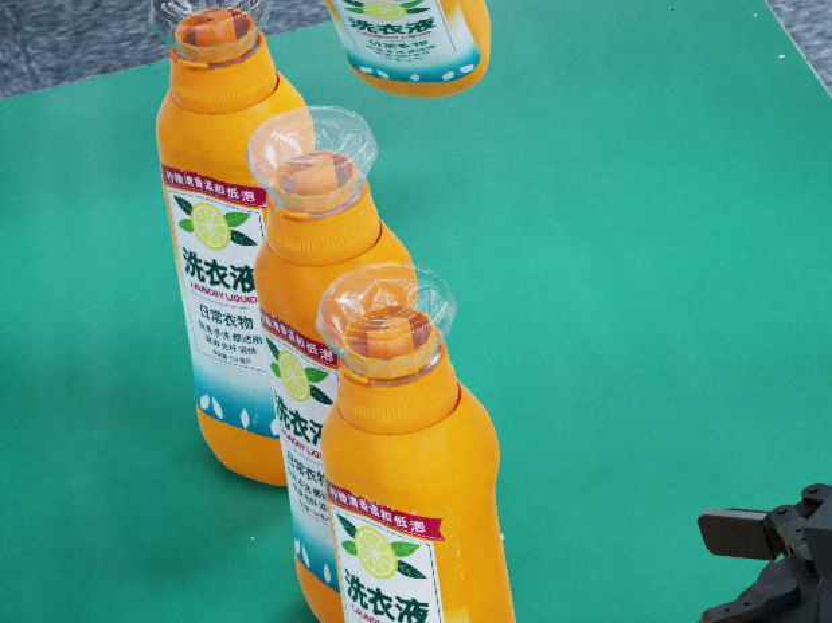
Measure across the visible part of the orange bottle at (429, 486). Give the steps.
Actual size: about 8.3 cm
Endpoints: (326, 496), (495, 480)
Size in the image = sqrt((495 - 326)^2 + (496 - 480)^2) = 170 px
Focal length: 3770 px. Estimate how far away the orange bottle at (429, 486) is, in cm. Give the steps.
Depth = focal length * actual size / size in the image = 3770 * 8.3 / 170 = 184.1 cm
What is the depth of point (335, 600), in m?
1.971
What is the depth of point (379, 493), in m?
1.743
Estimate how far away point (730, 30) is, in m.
2.451
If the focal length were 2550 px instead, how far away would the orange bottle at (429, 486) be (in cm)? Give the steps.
Depth = focal length * actual size / size in the image = 2550 * 8.3 / 170 = 124.5 cm
